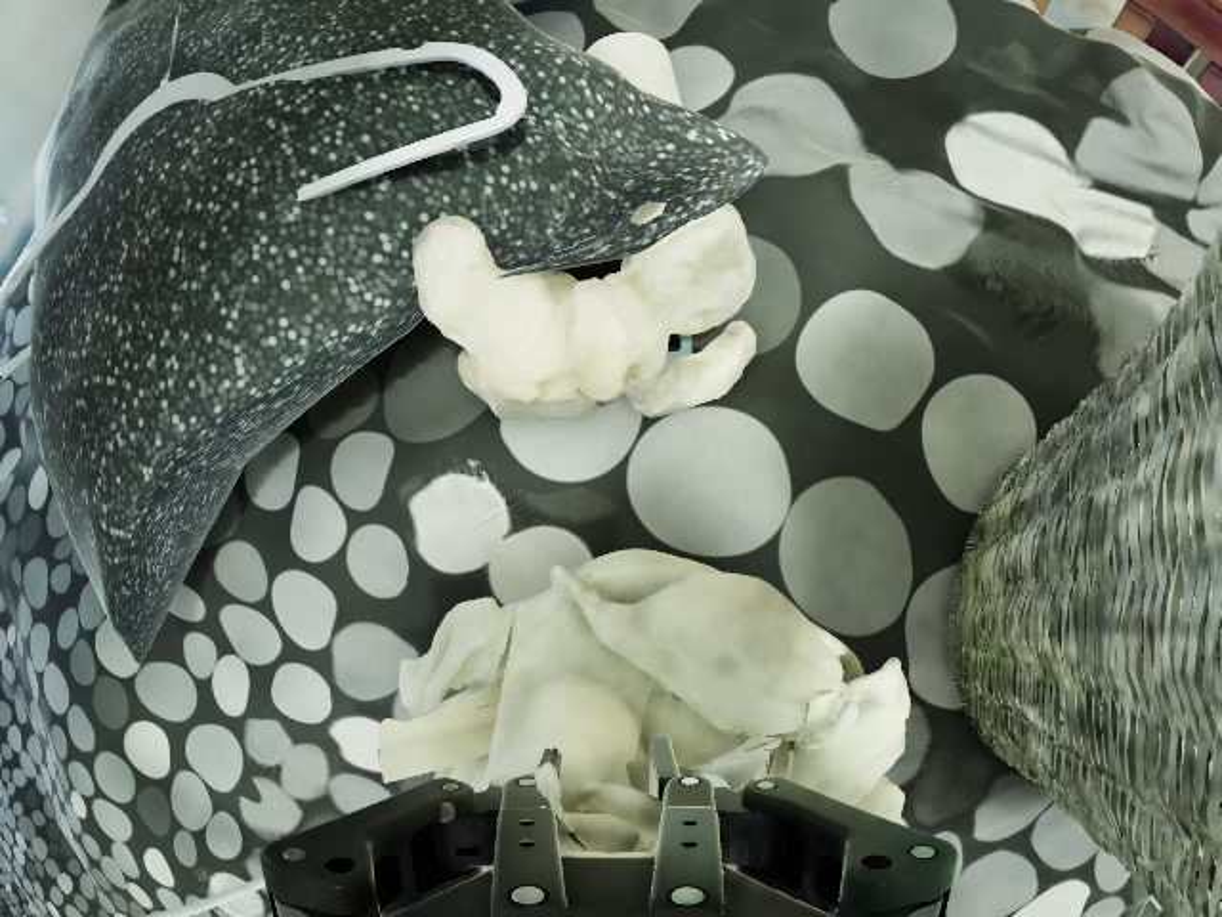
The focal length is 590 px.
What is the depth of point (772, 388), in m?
0.29
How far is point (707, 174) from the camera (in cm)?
24.8
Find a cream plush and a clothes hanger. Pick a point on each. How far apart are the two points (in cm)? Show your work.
Cream plush: pixel (625, 331), depth: about 24.4 cm
Clothes hanger: pixel (161, 98), depth: about 23.7 cm
Difference across the image: about 32.7 cm
Depth difference = 24.4 - 23.7 = 0.7 cm
Straight-line distance = sqrt(difference across the image^2 + depth difference^2) = sqrt(32.7^2 + 0.7^2) = 32.7 cm
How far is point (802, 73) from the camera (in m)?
0.32
